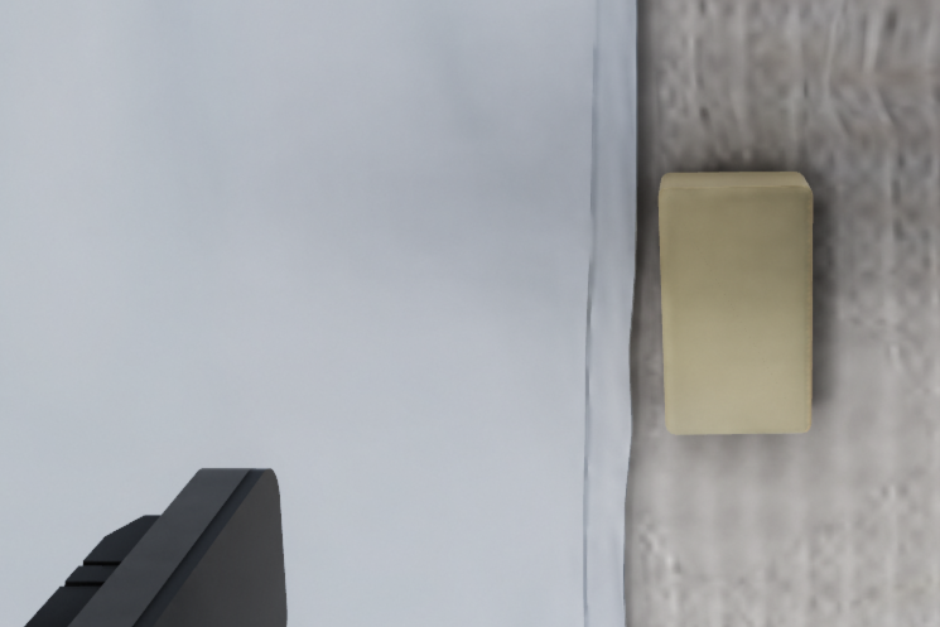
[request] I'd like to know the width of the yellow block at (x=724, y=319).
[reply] around 2.4cm
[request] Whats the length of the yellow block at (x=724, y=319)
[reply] around 4.3cm
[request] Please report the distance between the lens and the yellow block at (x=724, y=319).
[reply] around 23.5cm
